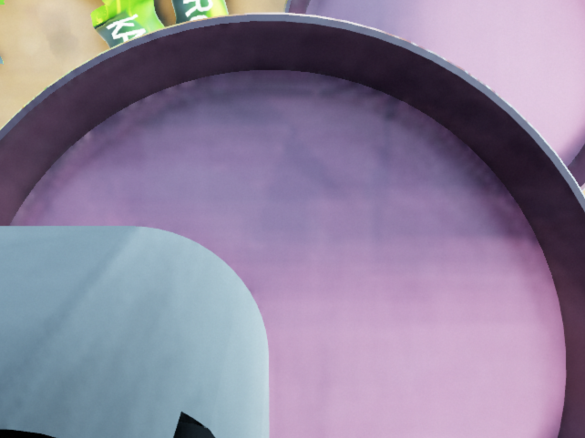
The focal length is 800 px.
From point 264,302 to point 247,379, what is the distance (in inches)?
3.40

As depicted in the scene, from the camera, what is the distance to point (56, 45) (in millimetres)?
303

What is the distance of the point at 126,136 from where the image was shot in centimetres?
11.5

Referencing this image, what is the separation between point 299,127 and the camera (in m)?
0.12

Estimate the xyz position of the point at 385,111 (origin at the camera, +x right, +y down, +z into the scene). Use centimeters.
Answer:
(1.3, -1.5, 11.5)

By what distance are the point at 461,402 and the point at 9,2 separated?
0.25 metres

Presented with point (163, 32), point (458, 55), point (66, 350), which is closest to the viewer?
point (66, 350)

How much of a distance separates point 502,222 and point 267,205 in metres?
0.03

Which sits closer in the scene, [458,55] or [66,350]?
[66,350]

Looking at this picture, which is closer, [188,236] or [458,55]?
[188,236]

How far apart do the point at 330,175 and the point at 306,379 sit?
0.03m

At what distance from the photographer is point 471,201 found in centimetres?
11.5

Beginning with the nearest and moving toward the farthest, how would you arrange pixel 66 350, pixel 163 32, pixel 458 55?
pixel 66 350 < pixel 163 32 < pixel 458 55

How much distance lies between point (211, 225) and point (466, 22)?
0.13m

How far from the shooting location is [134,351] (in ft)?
0.07

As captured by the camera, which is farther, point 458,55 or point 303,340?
point 458,55

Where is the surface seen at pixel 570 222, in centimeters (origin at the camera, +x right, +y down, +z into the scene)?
(3.6, 0.0, 10.5)

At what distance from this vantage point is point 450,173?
11.5 centimetres

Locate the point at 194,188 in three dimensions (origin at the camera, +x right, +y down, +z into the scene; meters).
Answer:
(-0.014, -0.004, 0.114)

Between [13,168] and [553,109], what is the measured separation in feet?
0.51

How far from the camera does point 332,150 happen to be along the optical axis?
0.12 m

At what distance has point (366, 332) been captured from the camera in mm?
114

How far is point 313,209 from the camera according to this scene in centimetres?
11.4
